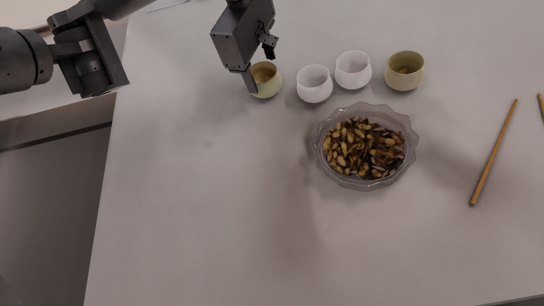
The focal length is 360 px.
[INFO] Distance (the clear bowl at <375, 112>, the white cup at <353, 68>): 15cm
[INFO] the white cup at <353, 68> vs the spot at <138, 246> nearer: the spot at <138, 246>
[INFO] lens-to-clear bowl at <375, 112> distance: 70cm
[INFO] measured depth of the wooden chopstick at <483, 178>: 61cm
[INFO] the spot at <391, 82> vs the spot at <492, 232> nearer: the spot at <492, 232>
